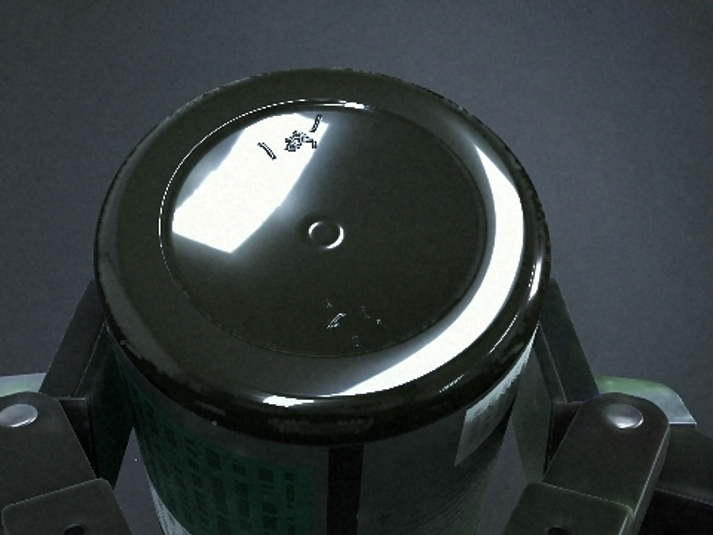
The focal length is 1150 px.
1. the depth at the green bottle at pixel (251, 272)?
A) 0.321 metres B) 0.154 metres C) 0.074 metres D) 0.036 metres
B
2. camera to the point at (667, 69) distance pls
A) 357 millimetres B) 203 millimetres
A
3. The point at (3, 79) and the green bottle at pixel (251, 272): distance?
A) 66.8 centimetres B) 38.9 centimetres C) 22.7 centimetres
C
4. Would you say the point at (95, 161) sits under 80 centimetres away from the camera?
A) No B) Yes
B
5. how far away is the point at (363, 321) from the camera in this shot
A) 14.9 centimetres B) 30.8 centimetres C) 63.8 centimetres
A
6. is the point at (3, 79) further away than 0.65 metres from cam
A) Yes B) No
B
